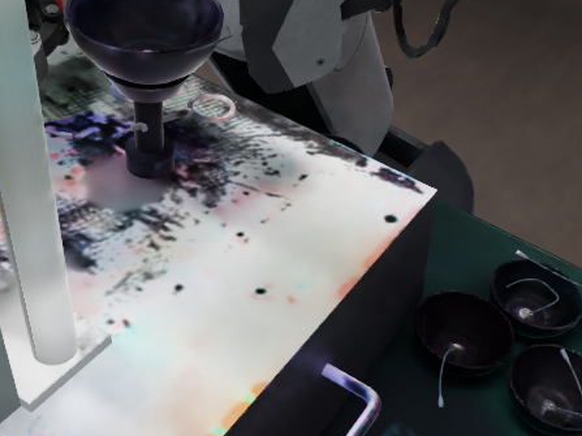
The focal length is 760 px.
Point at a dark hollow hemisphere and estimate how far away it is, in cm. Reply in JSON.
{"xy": [110, 17], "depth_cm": 40.6}
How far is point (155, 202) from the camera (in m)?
0.430
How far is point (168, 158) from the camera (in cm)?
43.9
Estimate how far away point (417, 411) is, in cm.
55.8
